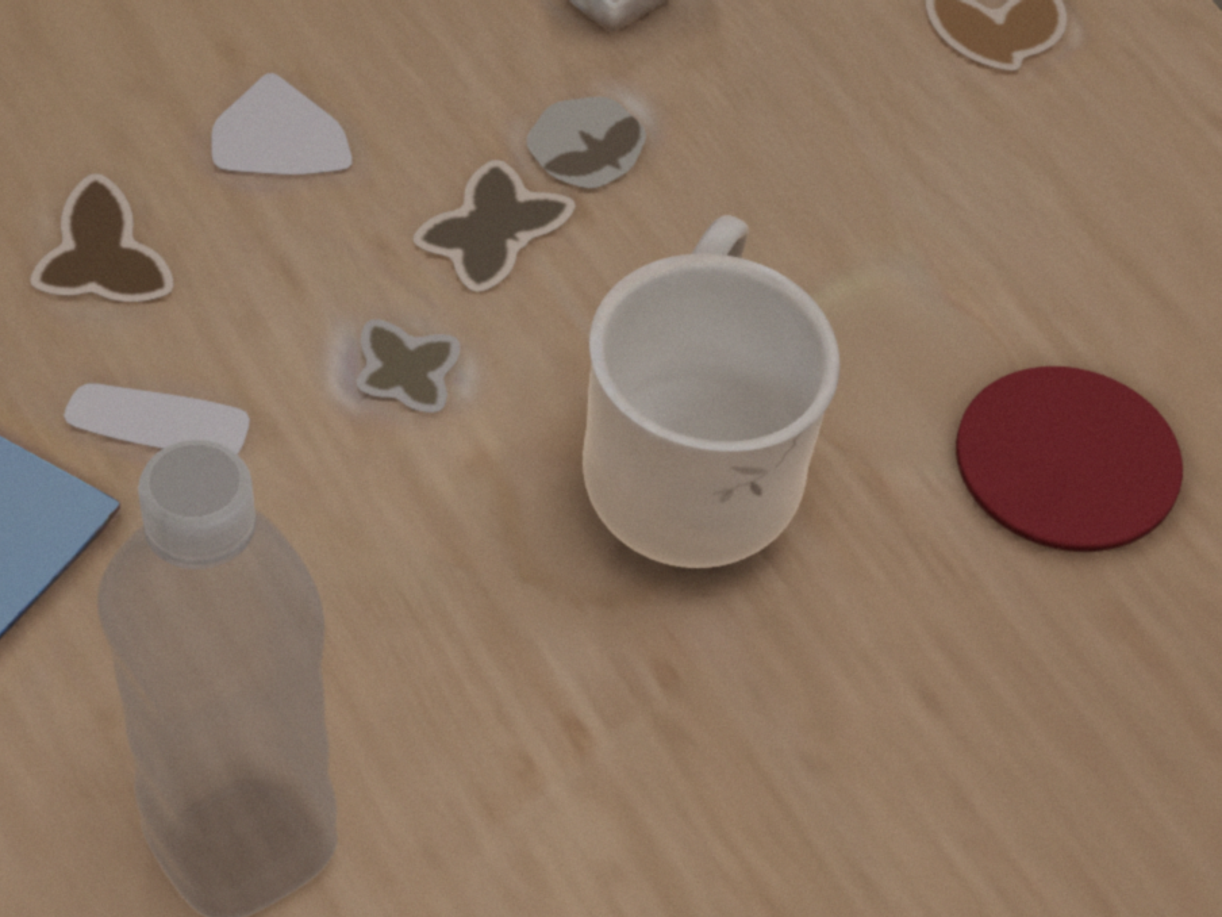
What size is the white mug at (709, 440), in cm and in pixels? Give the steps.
Real size ~ 13.6 cm
Edge pixels: (702, 567), (722, 216)
Size in pixels = sqrt((722 - 702)**2 + (567 - 216)**2) = 352 px
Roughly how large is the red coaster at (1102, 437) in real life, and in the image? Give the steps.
Real size ~ 9.2 cm
Edge pixels: (961, 423), (1177, 495)
Size in pixels = sqrt((1177 - 961)**2 + (495 - 423)**2) = 228 px
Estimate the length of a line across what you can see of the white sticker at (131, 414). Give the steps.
Real size ~ 7.5 cm
Edge pixels: (67, 404), (245, 434)
Size in pixels = sqrt((245 - 67)**2 + (434 - 404)**2) = 181 px
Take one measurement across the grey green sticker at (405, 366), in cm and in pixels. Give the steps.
Real size ~ 3.4 cm
Edge pixels: (366, 357), (444, 375)
Size in pixels = sqrt((444 - 366)**2 + (375 - 357)**2) = 80 px
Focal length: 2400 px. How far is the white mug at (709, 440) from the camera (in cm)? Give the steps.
Depth = focal length * real size / size in pixels = 2400 * 13.6 / 352 = 92.7 cm
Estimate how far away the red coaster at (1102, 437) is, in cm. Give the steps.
Depth = focal length * real size / size in pixels = 2400 * 9.2 / 228 = 96.8 cm
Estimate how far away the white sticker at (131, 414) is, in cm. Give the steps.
Depth = focal length * real size / size in pixels = 2400 * 7.5 / 181 = 99.4 cm
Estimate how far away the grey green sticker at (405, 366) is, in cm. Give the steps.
Depth = focal length * real size / size in pixels = 2400 * 3.4 / 80 = 102.0 cm
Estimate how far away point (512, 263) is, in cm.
103.6
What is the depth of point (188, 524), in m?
0.69
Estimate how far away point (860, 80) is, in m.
1.11
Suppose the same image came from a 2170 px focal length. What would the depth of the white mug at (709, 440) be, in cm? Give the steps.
Depth = focal length * real size / size in pixels = 2170 * 13.6 / 352 = 83.8 cm
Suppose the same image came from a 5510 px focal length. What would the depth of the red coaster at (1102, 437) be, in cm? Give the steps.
Depth = focal length * real size / size in pixels = 5510 * 9.2 / 228 = 222.3 cm
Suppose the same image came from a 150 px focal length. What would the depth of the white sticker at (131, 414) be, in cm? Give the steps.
Depth = focal length * real size / size in pixels = 150 * 7.5 / 181 = 6.2 cm
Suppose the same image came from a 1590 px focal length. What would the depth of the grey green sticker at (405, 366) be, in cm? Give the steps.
Depth = focal length * real size / size in pixels = 1590 * 3.4 / 80 = 67.6 cm
